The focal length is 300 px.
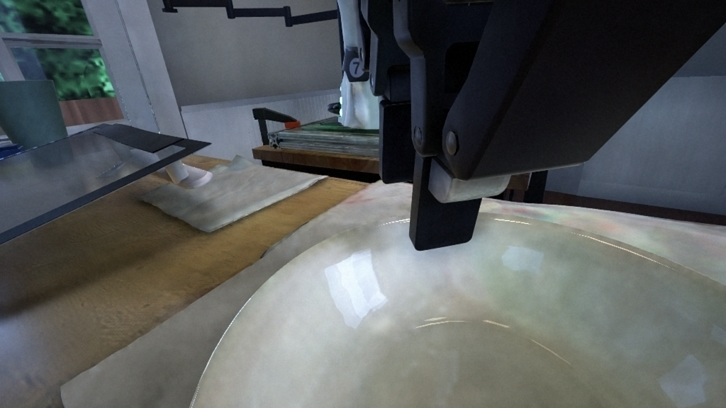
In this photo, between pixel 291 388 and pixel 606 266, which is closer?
pixel 291 388

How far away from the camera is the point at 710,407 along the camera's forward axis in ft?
0.239

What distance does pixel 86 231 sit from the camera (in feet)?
0.826

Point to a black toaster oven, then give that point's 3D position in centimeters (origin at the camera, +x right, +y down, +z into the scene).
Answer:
[29,195], at (-22.5, -0.5, 20.2)

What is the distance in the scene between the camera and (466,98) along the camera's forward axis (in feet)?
0.167

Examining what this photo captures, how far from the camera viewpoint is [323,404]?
86 millimetres

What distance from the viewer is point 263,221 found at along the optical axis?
0.248m

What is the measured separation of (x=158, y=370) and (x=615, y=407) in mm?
157

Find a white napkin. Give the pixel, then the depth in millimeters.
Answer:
(204, 210), 271 millimeters

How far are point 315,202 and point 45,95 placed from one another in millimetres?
511

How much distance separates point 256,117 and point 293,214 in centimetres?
57.7

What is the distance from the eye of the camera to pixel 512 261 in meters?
0.119

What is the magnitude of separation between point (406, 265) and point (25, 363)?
0.172 m

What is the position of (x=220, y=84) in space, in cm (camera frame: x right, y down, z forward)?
(-83.5, -70.2, 175.5)

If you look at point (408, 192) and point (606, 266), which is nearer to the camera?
point (606, 266)

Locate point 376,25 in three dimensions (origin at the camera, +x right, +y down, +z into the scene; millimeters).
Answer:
(4, -58, 97)

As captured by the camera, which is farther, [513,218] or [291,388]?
[513,218]

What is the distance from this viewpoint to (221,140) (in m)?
1.814

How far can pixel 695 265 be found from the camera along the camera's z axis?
0.159m
